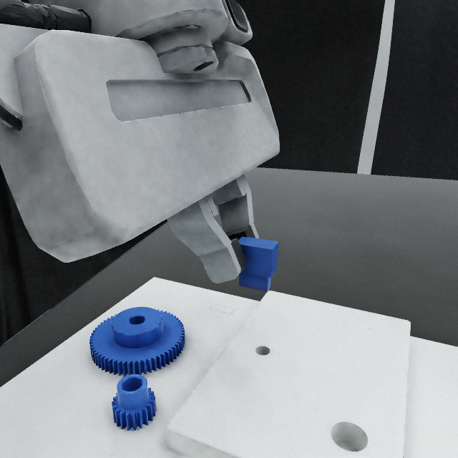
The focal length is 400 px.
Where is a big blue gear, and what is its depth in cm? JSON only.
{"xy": [129, 337], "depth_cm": 25.4}
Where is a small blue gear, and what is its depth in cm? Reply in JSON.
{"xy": [131, 407], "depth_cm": 20.7}
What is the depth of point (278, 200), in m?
0.642
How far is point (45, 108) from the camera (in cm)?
12.2
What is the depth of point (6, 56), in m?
0.127
